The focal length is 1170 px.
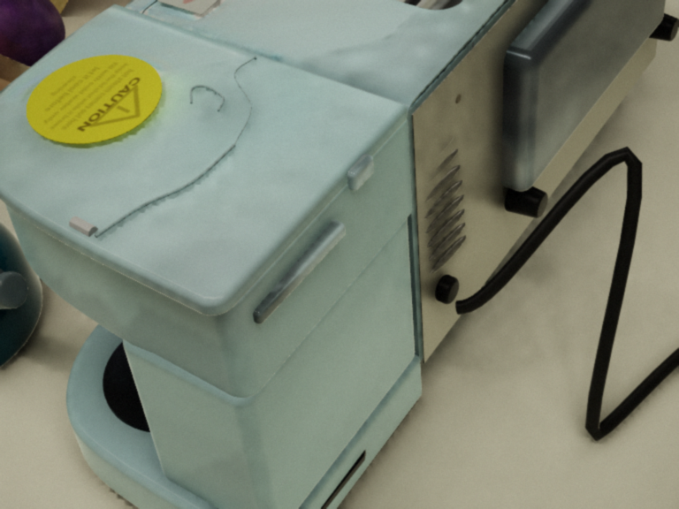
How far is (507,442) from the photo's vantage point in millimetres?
631

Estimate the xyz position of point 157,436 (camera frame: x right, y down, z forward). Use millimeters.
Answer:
(-86, 86, 553)

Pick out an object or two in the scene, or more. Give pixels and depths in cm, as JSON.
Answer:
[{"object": "black power cord", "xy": [630, 207], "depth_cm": 59.5}]

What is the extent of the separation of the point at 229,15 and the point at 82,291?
16.1 centimetres

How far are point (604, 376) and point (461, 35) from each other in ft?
0.640

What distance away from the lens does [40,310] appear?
0.720m

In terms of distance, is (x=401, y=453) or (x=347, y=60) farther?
(x=401, y=453)

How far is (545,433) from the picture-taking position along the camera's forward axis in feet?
2.078

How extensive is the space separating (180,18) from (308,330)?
0.180m

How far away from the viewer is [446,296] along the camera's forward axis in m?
0.606

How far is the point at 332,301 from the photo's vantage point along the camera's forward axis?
51.4 centimetres

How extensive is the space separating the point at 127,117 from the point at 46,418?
22.9cm

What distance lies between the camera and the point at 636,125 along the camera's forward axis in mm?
810

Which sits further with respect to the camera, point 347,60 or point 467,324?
point 467,324

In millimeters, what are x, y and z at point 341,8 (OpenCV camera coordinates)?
(1, -120, 572)

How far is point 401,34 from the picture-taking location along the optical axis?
55.1 centimetres

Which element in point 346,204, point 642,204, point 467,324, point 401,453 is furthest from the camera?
point 642,204

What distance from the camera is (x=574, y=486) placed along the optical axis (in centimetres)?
60.8
